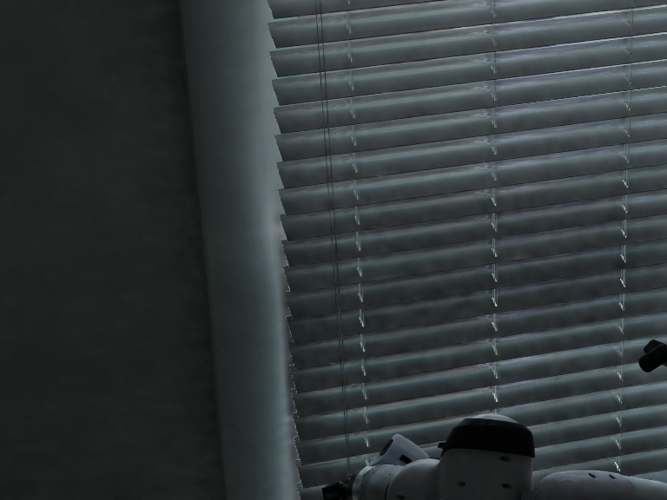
How far would I have to move to get from the surface at x=430, y=409 to the surface at x=461, y=424 in a straight line?
A) 1.0 metres
B) 0.7 metres
B) 0.7 metres
How far would I have to move to get from the surface at x=558, y=413 to the surface at x=95, y=386 in a straight line?
A) 0.8 metres
B) 0.5 metres
A) 0.8 metres
How far would I have to move to get from the surface at x=16, y=487 to the surface at x=624, y=216 in a straight line?
A) 1.9 metres
B) 3.4 metres
C) 1.1 metres
C) 1.1 metres
Estimate the camera's range to the surface at x=95, y=386.
A) 2.5 metres
B) 1.4 metres
A) 2.5 metres
Where along the depth axis is the surface at x=16, y=487, counting from the camera?
A) 2.5 metres
B) 1.7 metres
A) 2.5 metres
